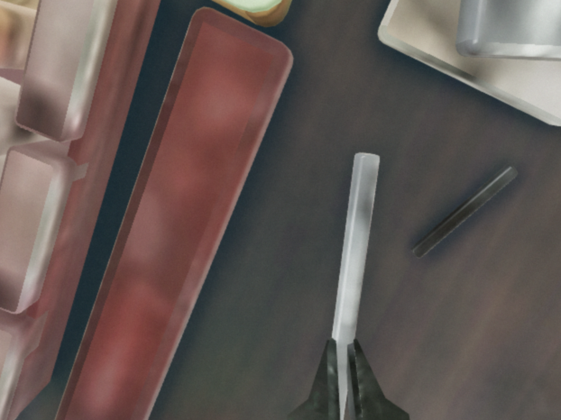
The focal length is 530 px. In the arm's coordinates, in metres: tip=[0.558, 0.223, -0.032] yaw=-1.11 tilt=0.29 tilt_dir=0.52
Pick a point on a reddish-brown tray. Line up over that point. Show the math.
Reddish-brown tray: pixel (80, 53)
Going straight down, the gripper lands at: (338, 298)
Offset right in the image: about -0.063 m
Offset up in the image: about 0.078 m
Image right, in the arm's axes = (cos(yaw), sin(yaw)) = (cos(-1.11), sin(-1.11)) = (0.445, -0.896)
Image up, in the arm's axes = (-sin(yaw), cos(yaw)) = (0.896, 0.445)
Move = offset right * image right + offset up * image up = -0.063 * (0.445, -0.896) + 0.078 * (0.896, 0.445) = (0.042, 0.091) m
Target = tip + move = (0.558, 0.223) + (0.042, 0.091) = (0.600, 0.314) m
Length of the move = sqrt(0.042^2 + 0.091^2) = 0.100 m
Lined up already (within 0.02 m)? 0.100 >= 0.02, so no
